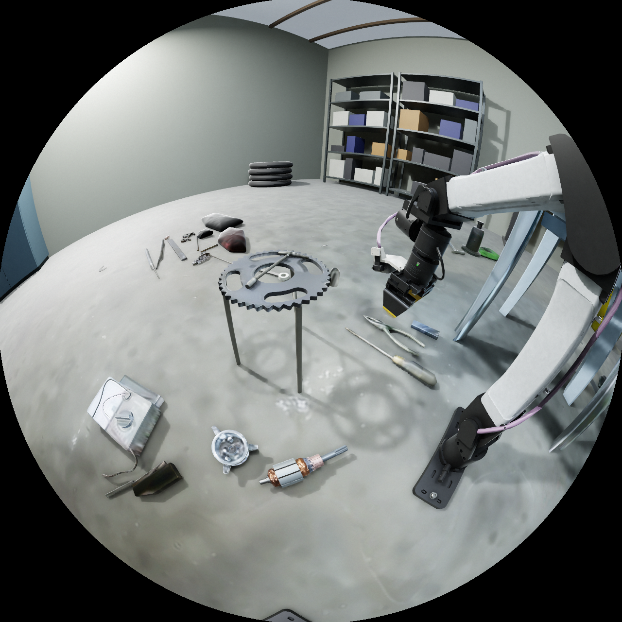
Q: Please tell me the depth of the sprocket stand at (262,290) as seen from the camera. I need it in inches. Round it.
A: 10
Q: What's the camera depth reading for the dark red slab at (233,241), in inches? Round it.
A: 32
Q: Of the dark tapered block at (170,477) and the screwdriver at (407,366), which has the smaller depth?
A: dark tapered block
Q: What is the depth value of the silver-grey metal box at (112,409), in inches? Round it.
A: 10
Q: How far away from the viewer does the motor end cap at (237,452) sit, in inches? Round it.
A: 11
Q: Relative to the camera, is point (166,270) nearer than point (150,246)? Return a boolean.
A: true
